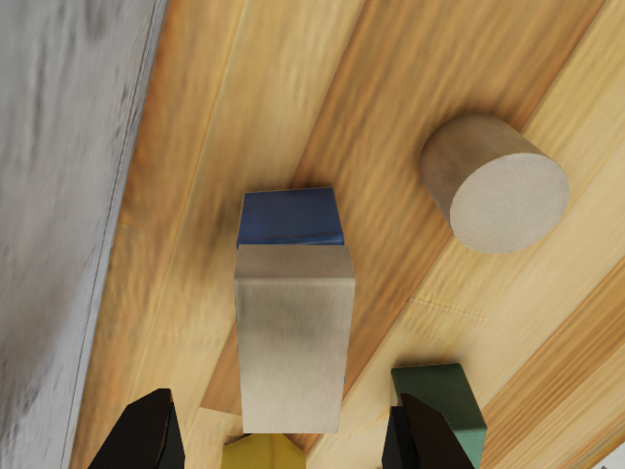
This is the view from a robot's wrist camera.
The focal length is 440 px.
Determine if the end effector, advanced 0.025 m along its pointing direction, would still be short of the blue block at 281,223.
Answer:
Yes.
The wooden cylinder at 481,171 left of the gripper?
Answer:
No.
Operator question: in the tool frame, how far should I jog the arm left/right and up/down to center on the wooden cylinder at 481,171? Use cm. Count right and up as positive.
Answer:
(4.7, 5.8)
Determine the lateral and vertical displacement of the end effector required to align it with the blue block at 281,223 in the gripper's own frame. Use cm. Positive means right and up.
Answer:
(-0.1, 3.9)
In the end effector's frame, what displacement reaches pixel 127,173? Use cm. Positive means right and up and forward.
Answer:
(-4.9, 4.4, 5.6)
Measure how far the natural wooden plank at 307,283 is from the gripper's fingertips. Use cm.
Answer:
3.9
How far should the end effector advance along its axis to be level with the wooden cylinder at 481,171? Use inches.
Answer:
1.1
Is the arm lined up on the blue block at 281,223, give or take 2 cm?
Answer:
No.
